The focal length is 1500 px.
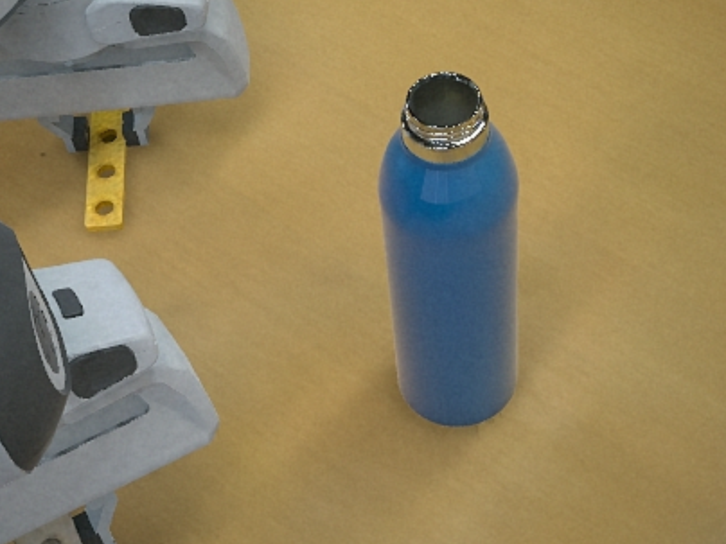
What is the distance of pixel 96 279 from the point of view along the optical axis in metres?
0.684

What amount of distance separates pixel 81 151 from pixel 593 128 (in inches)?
13.12

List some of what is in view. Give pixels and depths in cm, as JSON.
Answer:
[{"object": "yellow strip", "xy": [110, 122], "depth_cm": 98.6}, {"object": "blue bottle", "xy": [471, 254], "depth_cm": 70.8}]

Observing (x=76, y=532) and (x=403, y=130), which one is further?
(x=76, y=532)

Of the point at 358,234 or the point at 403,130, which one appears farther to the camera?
the point at 358,234

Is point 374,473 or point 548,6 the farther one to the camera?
point 548,6

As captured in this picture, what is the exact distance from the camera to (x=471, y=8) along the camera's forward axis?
1.032 meters

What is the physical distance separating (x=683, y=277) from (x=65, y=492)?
1.279ft

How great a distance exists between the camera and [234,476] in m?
0.833

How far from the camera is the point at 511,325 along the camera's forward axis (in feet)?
2.576

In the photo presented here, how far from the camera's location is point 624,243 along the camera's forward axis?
90.6cm

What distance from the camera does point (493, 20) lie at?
3.358ft

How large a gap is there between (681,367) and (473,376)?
135mm

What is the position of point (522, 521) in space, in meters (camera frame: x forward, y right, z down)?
(0.803, 0.085, 0.134)

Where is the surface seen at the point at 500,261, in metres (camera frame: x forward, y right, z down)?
(0.727, 0.067, -0.005)

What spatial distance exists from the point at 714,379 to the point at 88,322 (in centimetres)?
37.2

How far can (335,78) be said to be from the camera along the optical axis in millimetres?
1004

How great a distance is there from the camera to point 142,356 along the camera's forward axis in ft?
2.172
